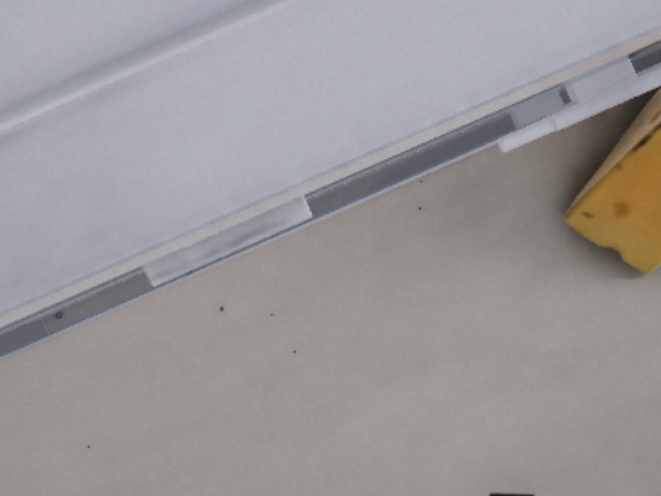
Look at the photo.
What's the depth to point (604, 405)? Measure in mm. 356 millimeters
What's the camera's distance to point (103, 475)? Measure in mm. 356 millimeters
Point (103, 475) from point (192, 38), distance? Measure in mm. 263 millimeters
For my depth test, please say which of point (423, 25) and point (163, 461) is the farther object. point (163, 461)
Taking depth into account, what's the distance between point (493, 376) and point (391, 292)? Measure in mm. 44 millimeters
Is it point (493, 376) or point (192, 38) that's farther from the camera? point (493, 376)
Where along the depth axis is point (391, 292), counting from the camera? Measure in mm. 355 millimeters
Distance of point (423, 25) relative to point (604, 405)? Measure in mm. 261 millimeters
